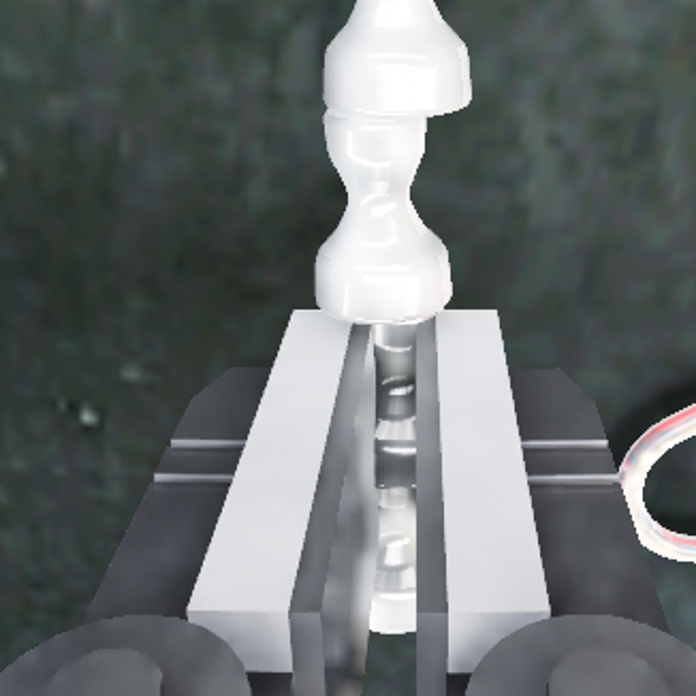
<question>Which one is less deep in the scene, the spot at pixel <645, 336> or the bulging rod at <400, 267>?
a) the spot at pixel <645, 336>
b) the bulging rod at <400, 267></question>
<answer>b)</answer>
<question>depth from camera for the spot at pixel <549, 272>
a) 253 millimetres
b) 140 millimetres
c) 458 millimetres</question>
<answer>b)</answer>
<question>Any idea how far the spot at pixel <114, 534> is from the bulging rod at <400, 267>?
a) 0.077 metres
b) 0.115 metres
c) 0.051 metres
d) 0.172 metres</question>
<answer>b)</answer>
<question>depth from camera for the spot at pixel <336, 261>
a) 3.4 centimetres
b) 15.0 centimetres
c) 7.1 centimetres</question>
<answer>c)</answer>
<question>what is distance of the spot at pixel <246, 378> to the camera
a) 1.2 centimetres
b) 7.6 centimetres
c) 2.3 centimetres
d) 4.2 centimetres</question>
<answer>b)</answer>
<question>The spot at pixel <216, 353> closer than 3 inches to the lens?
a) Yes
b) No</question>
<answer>b)</answer>
